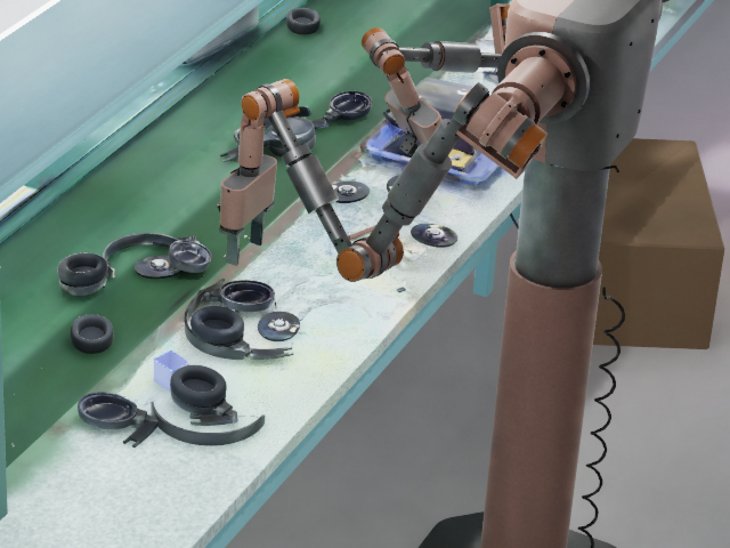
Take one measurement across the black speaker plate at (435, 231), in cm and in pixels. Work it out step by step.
True size ≈ 9.6 cm
Opposite edges: (410, 230), (457, 239)
Size in pixels = sqrt((457 - 410)^2 + (239 - 230)^2) = 48 px
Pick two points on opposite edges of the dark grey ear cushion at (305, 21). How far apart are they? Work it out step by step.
True size ≈ 8.0 cm
Opposite edges: (286, 21), (320, 21)
Size in pixels = 320 - 286 = 34 px
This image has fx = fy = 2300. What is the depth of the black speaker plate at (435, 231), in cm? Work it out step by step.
Distance from the camera = focal length * true size / size in pixels = 2300 * 9.6 / 48 = 460.0 cm
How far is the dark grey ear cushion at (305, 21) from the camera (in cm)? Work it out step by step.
Distance from the camera = focal length * true size / size in pixels = 2300 * 8.0 / 34 = 541.2 cm
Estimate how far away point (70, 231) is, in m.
4.59
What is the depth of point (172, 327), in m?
4.31
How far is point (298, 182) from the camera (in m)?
4.03
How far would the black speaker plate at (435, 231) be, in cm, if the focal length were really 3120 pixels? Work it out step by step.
Distance from the camera = focal length * true size / size in pixels = 3120 * 9.6 / 48 = 624.0 cm
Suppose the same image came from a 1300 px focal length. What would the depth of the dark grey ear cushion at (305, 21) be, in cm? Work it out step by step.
Distance from the camera = focal length * true size / size in pixels = 1300 * 8.0 / 34 = 305.9 cm
